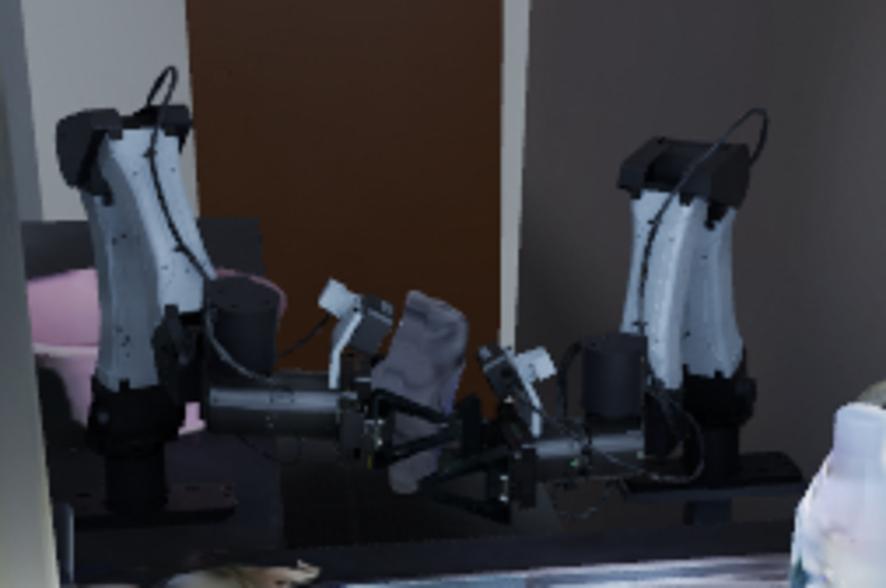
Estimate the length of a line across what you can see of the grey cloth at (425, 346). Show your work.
True span ~ 8.7 cm
Edge pixels: (408, 398), (441, 301)
Span in the image = sqrt((441 - 408)**2 + (398 - 301)**2) = 102 px
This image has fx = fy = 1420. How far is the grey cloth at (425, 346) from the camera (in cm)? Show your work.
Depth = focal length * true span / span in the image = 1420 * 8.7 / 102 = 121.1 cm
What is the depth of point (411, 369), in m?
1.16
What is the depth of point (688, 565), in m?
1.40
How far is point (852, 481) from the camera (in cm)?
76.5
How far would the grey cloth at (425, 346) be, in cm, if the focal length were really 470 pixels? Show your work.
Depth = focal length * true span / span in the image = 470 * 8.7 / 102 = 40.1 cm
